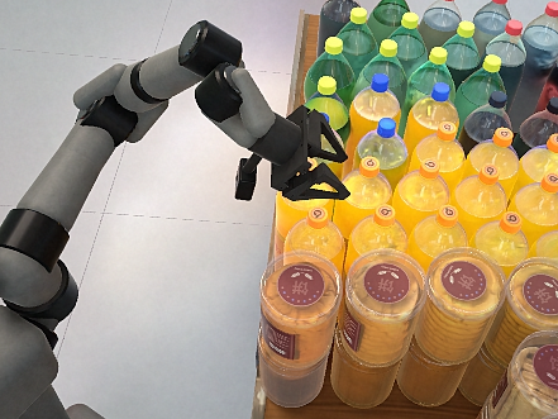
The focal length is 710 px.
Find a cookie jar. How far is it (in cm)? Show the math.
Location: (363, 368)
Endpoints: (334, 344), (400, 362)
Size in pixels = √((400 − 334)² + (362 − 344)²) = 68 px
Physical size ≈ 10.7 cm
Distance from the camera = focal length × physical size / size in pixels = 710 × 10.7 / 68 = 111.7 cm
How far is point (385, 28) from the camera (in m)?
1.457
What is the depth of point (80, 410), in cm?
182.3
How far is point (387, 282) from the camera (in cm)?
99.0
